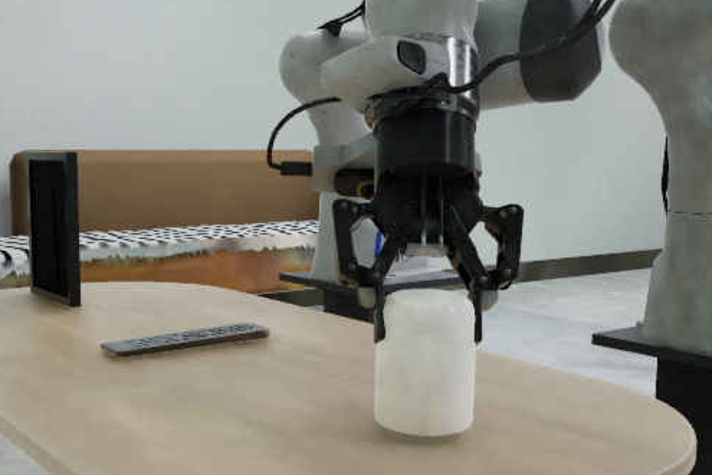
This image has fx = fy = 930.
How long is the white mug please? Best guess, 10.5 cm.
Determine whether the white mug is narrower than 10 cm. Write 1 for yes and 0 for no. 1
